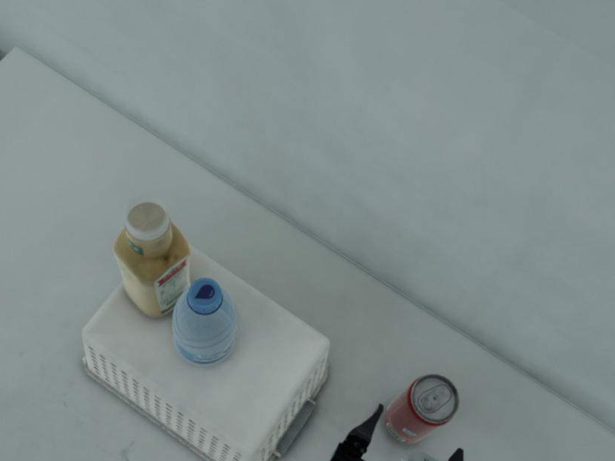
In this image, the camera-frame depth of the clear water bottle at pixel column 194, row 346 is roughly eighty-one centimetres.
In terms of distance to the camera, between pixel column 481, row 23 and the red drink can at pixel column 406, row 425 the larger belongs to the red drink can at pixel column 406, row 425.
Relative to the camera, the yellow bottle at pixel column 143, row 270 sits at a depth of seventy-eight centimetres.
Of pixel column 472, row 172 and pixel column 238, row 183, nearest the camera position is pixel column 472, row 172.
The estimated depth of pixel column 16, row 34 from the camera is one hundred fifteen centimetres.
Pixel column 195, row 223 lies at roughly one hundred eleven centimetres from the camera.
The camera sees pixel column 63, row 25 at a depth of one hundred four centimetres.
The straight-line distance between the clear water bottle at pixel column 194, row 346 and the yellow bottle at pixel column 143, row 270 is nine centimetres.
